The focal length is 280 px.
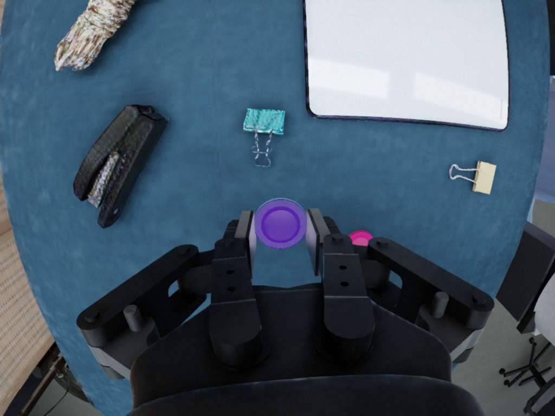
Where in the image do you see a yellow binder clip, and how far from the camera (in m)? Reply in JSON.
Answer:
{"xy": [488, 173], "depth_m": 0.232}

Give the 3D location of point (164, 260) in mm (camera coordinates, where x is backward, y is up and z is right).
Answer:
(-101, -21, -44)

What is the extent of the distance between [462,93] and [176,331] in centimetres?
29.2

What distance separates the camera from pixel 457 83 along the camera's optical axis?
8.28 inches

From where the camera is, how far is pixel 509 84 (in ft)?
0.674

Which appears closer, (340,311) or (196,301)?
(340,311)

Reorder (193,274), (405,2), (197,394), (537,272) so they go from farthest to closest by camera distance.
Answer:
(537,272) > (405,2) > (193,274) > (197,394)

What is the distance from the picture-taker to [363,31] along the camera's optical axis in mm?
199

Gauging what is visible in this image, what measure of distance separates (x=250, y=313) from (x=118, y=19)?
25.5 centimetres

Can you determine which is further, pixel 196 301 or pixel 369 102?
pixel 369 102

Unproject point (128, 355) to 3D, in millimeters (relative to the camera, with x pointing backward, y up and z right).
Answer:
(-64, -42, -42)

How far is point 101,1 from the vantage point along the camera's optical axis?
0.153 meters

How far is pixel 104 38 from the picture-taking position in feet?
0.600

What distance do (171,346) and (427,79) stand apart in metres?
0.271

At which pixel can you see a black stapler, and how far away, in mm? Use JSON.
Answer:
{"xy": [102, 175], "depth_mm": 225}

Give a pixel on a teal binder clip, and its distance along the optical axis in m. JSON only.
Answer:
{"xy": [276, 120], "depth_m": 0.218}

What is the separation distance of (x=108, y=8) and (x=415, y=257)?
0.276 m

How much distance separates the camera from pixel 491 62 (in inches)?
7.84

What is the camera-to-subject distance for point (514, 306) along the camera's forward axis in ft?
1.145

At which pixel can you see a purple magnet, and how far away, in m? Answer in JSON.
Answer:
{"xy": [277, 220], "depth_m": 0.154}

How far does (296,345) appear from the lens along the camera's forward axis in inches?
2.48
